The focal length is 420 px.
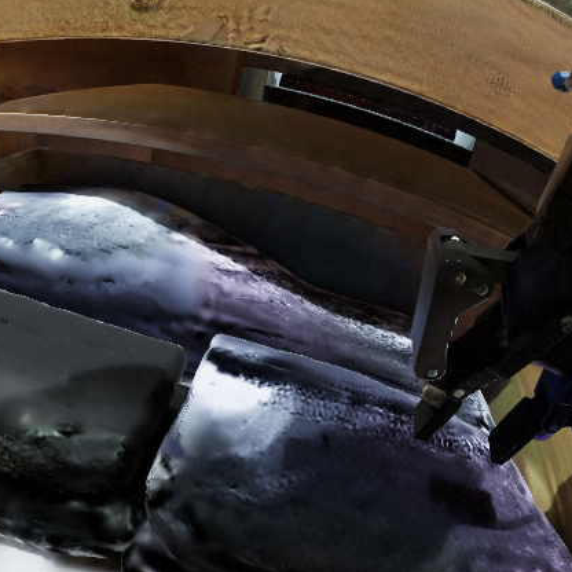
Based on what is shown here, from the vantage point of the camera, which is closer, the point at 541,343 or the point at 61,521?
the point at 541,343

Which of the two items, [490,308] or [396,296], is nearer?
[490,308]

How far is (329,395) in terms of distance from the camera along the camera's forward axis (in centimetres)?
27.6

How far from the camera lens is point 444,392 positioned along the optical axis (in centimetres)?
18.0

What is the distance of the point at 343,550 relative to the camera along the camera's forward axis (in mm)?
184

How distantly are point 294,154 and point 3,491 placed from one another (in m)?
0.310

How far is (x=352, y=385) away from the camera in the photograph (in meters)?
0.292

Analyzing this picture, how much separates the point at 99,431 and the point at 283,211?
293 mm

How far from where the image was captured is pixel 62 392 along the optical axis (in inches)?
8.35

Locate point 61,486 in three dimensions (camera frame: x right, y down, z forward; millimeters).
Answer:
(-121, 108, 184)

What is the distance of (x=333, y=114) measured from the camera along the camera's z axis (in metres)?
1.786

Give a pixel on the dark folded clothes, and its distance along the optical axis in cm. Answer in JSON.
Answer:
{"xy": [437, 547], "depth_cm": 19.4}

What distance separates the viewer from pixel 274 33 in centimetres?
25.6

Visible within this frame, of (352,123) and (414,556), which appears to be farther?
(352,123)

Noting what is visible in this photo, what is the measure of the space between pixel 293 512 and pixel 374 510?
0.158 ft

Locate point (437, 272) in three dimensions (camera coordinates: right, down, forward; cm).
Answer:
(5.4, -0.6, 14.1)

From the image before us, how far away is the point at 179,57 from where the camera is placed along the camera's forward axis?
3.175ft

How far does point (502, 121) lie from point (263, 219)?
0.256 meters
